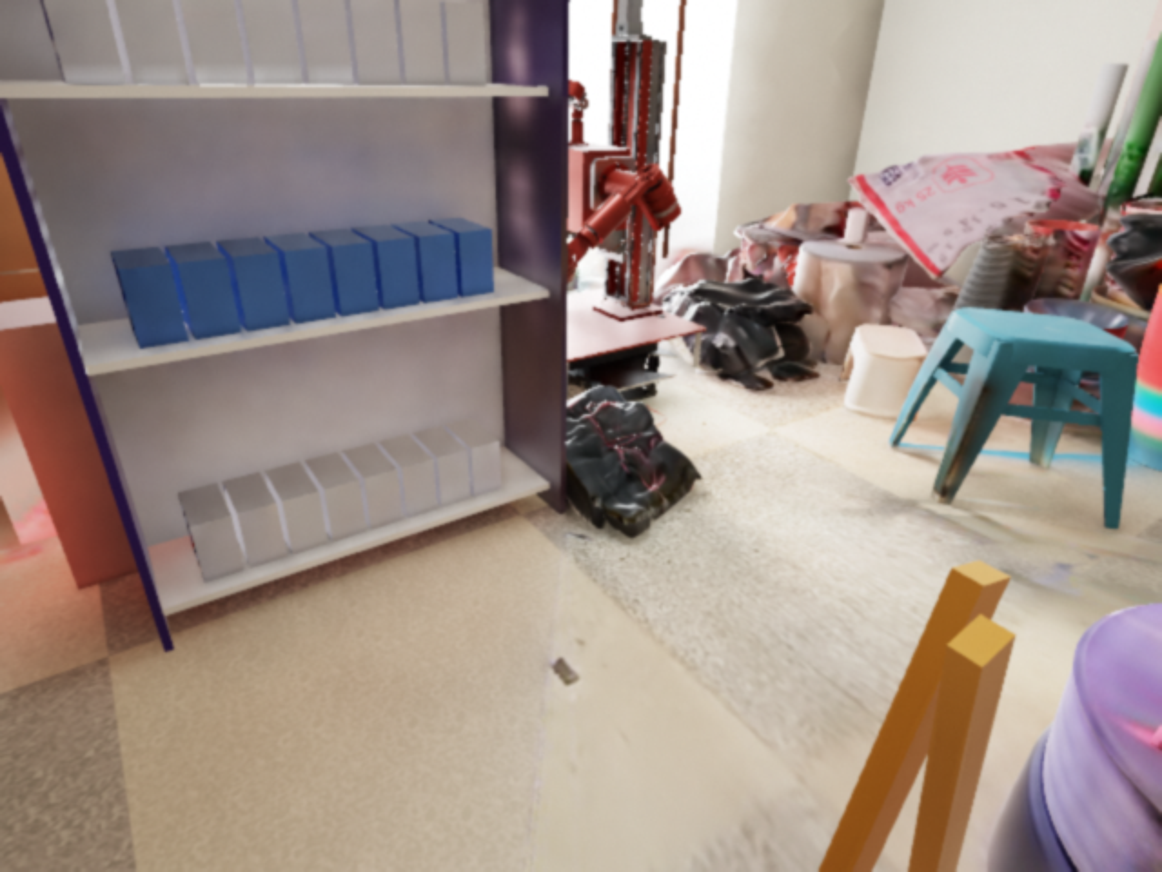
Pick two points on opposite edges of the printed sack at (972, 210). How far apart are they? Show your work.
Real size ~ 68.2 cm
Edges: (891, 236), (1075, 179)
Size in the image = sqrt((1075 - 891)**2 + (236 - 179)**2) = 193 px
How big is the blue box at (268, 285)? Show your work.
Real size ~ 66.8 cm
Edges: (123, 300), (493, 263)
Size in the image = sqrt((493 - 123)**2 + (300 - 263)**2) = 372 px
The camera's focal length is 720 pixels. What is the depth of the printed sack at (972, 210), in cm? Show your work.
Distance = focal length * real size / size in the image = 720 * 68.2 / 193 = 254.4 cm
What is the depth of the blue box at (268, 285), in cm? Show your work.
Distance = focal length * real size / size in the image = 720 * 66.8 / 372 = 129.3 cm
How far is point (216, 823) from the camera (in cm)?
105.6
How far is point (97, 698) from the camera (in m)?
1.258
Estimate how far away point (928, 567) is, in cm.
164.0
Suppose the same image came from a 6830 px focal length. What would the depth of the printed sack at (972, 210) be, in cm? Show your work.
Distance = focal length * real size / size in the image = 6830 * 68.2 / 193 = 2413.5 cm
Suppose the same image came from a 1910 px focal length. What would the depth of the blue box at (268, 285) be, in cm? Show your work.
Distance = focal length * real size / size in the image = 1910 * 66.8 / 372 = 343.0 cm
